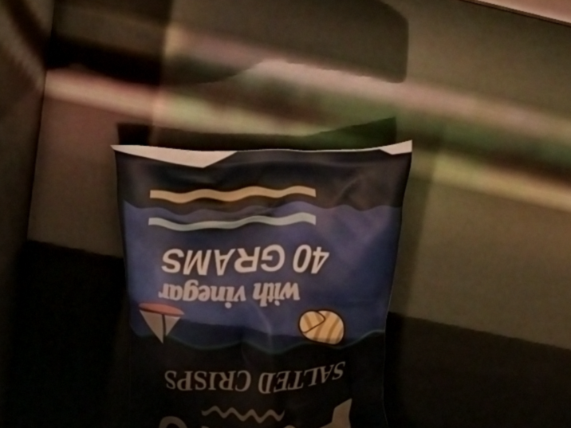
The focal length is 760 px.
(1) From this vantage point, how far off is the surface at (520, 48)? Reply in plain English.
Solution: It's about 36.7 centimetres away.
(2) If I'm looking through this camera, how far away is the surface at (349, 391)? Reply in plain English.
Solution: Close to 38.5 centimetres.
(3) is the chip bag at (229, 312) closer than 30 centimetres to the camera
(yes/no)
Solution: No
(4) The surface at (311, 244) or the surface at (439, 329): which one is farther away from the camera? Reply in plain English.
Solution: the surface at (439, 329)
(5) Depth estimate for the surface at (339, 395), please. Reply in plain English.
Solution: Estimated at 38.1 centimetres.
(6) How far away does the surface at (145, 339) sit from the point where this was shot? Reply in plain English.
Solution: It's 36.2 centimetres away.
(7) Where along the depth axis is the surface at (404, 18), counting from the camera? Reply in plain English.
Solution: I'd estimate 36.2 centimetres.
